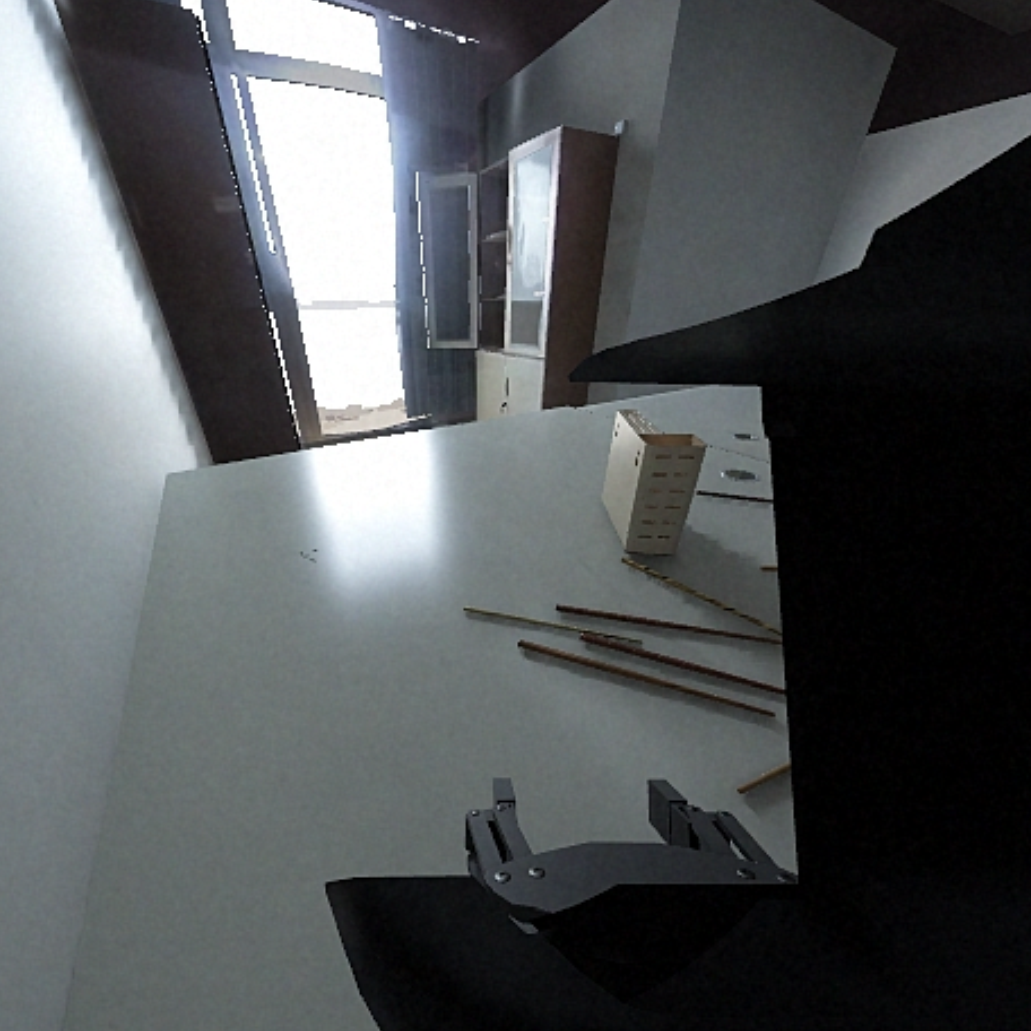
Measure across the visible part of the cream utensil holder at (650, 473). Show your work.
True span: about 16.7 cm
Edge pixels: (631, 551), (661, 434)
Span in the image = sqrt((661 - 631)^2 + (551 - 434)^2) = 121 px
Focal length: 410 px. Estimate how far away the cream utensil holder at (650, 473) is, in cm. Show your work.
Depth = focal length * true span / span in the image = 410 * 16.7 / 121 = 56.6 cm
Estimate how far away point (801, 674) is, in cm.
1.4
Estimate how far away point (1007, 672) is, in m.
0.013
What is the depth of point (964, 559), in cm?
1.3
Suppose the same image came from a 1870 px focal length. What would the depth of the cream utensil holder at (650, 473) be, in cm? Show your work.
Depth = focal length * true span / span in the image = 1870 * 16.7 / 121 = 258.1 cm
